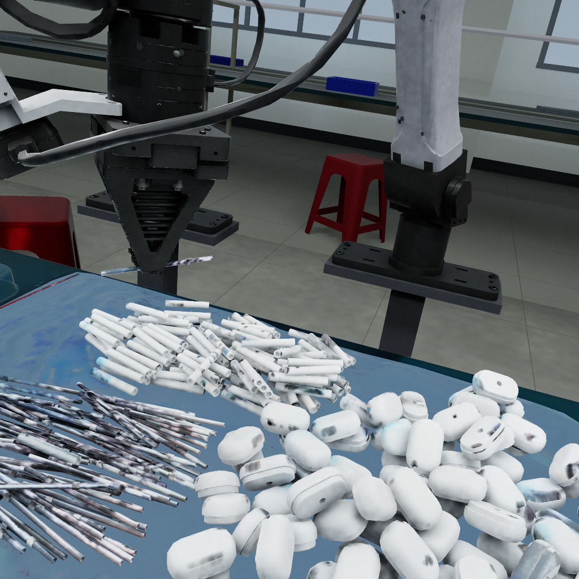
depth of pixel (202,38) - 304 mm.
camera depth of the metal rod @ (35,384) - 388 mm.
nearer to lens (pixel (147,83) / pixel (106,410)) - Pixel (147,83).
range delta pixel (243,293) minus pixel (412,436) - 1956 mm.
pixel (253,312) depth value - 2146 mm.
